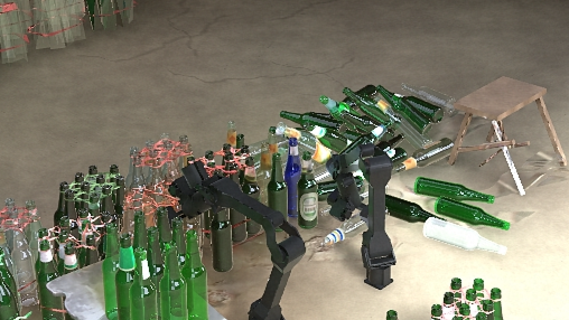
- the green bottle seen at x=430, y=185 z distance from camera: 3.9 m.
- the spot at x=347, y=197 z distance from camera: 3.6 m.
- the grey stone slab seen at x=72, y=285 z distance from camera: 3.0 m.
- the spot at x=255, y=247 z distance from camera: 3.6 m.
